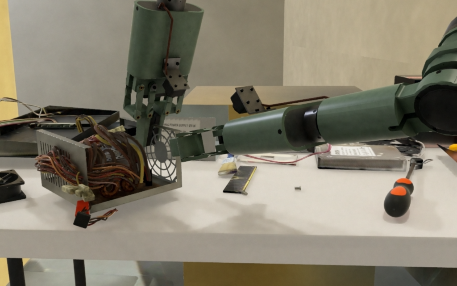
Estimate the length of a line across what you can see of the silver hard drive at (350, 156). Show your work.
Actual size ≈ 15.1 cm
Edges: (315, 156), (406, 158)
Size in the image = √((406 - 315)² + (158 - 156)²) = 91 px
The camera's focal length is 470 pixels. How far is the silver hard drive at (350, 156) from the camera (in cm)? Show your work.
Distance from the camera = focal length · actual size / size in the image = 470 · 15.1 / 91 = 78.0 cm
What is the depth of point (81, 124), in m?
0.690
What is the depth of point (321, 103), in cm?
45.6
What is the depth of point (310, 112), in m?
0.466
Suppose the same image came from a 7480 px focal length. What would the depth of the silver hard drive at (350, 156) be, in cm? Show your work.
Distance from the camera = focal length · actual size / size in the image = 7480 · 15.1 / 91 = 1241.2 cm
